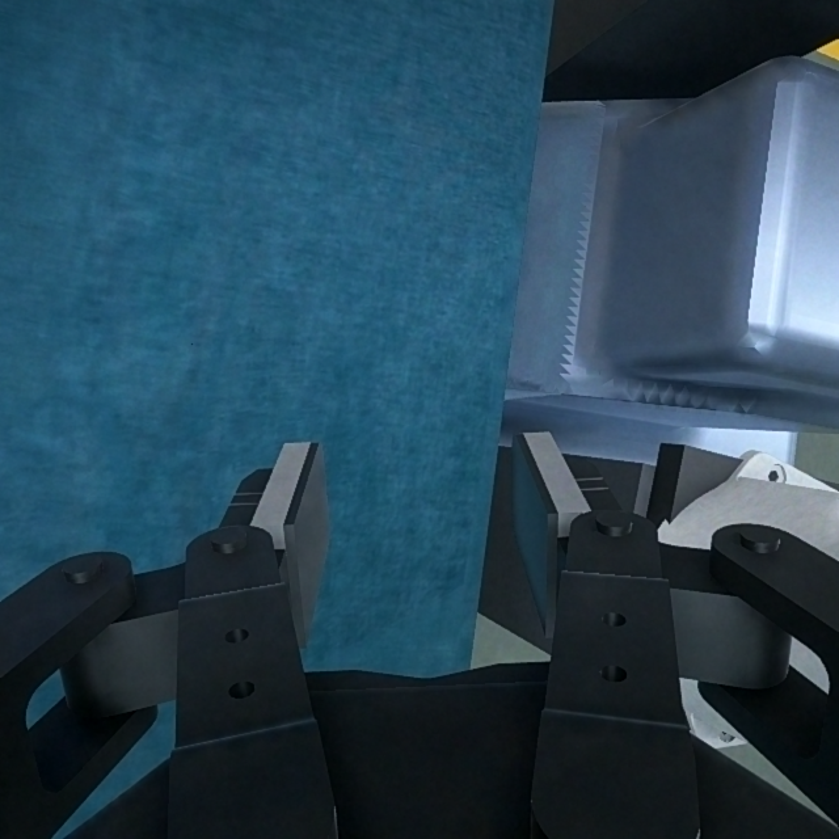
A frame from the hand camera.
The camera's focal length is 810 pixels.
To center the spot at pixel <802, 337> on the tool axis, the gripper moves 9.8 inches right and 2.4 inches down.
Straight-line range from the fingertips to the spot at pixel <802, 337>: 17.2 inches.
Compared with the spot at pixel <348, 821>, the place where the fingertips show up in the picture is higher.
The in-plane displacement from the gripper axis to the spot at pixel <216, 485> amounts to 3.9 inches left and 4.2 inches down.
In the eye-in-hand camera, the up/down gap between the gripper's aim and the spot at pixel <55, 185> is 1.5 inches up.
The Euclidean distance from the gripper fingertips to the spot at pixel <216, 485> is 11.0 inches.
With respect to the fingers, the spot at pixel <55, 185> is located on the left.
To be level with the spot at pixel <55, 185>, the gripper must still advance 10.3 inches.
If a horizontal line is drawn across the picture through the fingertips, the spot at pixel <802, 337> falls above it.
